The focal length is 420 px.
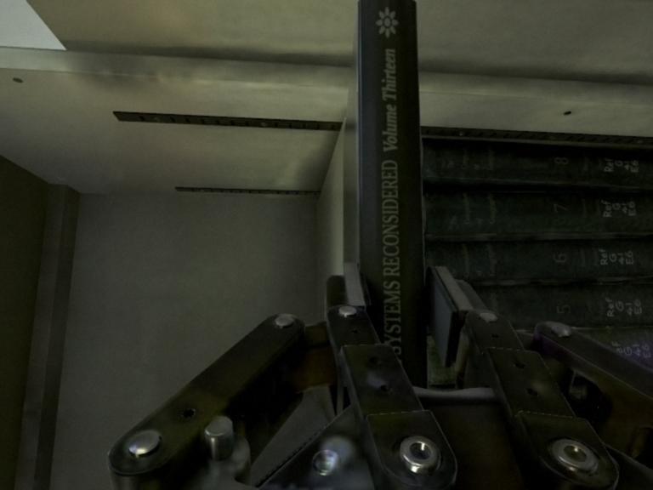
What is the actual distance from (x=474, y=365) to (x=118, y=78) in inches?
13.72

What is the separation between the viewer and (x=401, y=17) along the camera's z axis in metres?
0.16

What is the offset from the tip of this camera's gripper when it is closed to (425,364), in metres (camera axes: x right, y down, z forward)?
(0.009, 0.025, -0.021)

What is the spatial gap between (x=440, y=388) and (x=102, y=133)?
46.5 centimetres

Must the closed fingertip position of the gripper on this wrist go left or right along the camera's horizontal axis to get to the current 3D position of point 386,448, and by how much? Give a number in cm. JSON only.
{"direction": "left", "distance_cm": 1.7}

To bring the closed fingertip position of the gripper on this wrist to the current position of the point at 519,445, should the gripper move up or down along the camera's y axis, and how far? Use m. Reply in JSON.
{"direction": "down", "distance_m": 0.019}

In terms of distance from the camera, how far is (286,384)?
116 millimetres

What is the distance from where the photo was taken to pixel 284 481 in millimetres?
71

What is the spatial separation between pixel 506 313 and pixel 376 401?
41.0cm

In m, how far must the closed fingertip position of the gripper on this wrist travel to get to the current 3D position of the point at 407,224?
0.03

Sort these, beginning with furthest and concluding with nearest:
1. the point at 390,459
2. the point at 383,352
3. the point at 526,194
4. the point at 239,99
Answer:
the point at 526,194
the point at 239,99
the point at 383,352
the point at 390,459

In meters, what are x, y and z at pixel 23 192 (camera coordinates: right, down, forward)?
(-0.391, -0.067, 0.538)

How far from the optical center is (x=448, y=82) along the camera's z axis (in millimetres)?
361

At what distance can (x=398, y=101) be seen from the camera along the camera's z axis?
6.23 inches

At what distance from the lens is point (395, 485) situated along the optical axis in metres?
0.06

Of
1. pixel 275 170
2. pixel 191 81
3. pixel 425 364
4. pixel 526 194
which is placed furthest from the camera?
pixel 275 170

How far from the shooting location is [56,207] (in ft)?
1.95

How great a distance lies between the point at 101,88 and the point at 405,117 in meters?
0.30

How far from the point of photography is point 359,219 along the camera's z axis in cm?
15.6

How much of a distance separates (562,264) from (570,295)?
0.112 ft

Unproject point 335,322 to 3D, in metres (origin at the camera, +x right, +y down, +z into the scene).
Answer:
(0.002, 0.022, 0.115)

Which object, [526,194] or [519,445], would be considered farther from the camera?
[526,194]

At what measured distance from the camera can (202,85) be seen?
34.7 centimetres

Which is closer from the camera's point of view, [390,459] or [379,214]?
[390,459]

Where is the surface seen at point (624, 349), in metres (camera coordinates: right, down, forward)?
(0.319, 0.112, 0.447)

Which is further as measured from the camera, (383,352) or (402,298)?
(402,298)

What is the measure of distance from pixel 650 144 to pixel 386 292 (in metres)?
0.48
